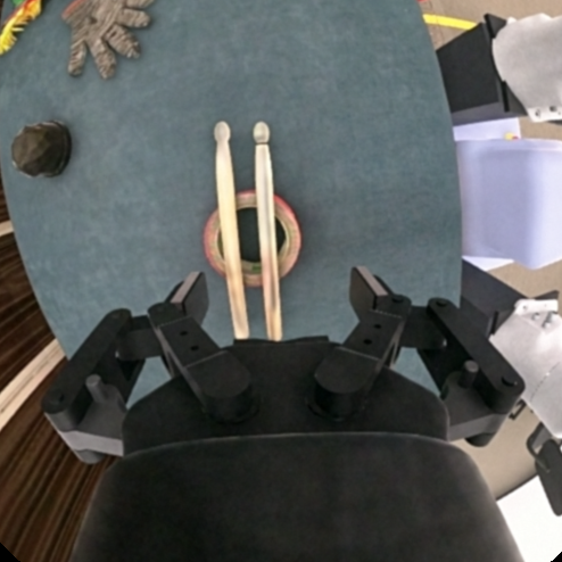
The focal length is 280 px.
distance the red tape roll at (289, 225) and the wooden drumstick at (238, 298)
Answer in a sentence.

The red tape roll at (289, 225) and the wooden drumstick at (238, 298) are 3.8 inches apart.

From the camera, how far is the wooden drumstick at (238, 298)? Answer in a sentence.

The distance between the lens and the wooden drumstick at (238, 298) is 11.8 inches.

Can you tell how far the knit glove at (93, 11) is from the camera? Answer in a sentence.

From the viewpoint of this photo, the knit glove at (93, 11) is 7.2 inches away.

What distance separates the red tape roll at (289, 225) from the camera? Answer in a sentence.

From the lens, the red tape roll at (289, 225) is about 11.2 inches away.

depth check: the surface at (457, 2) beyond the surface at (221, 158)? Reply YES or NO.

YES.

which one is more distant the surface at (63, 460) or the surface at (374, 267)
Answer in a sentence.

In this photo, of the surface at (63, 460) and the surface at (374, 267), the more distant one is the surface at (63, 460).

